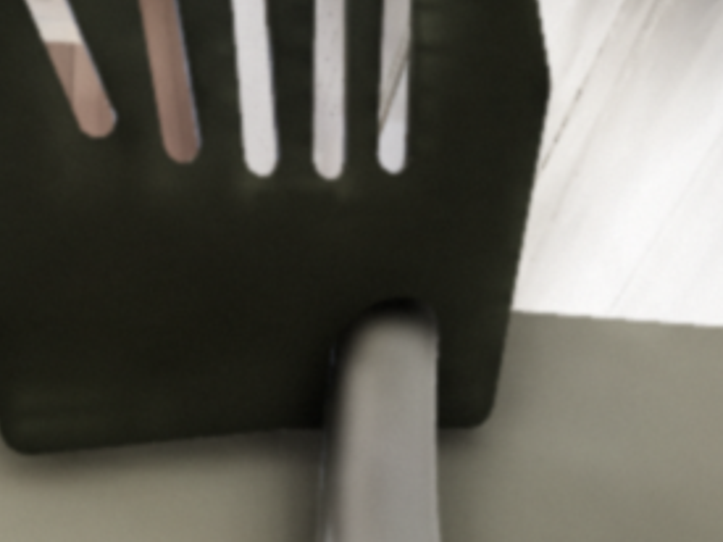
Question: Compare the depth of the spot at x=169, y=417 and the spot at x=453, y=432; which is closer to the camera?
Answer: spot at x=169, y=417

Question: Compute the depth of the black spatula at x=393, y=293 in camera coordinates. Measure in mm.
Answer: 129

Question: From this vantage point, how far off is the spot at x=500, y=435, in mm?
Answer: 138

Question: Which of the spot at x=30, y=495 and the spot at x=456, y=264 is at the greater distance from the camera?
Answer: spot at x=456, y=264

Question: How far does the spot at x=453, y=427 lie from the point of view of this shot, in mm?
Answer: 132

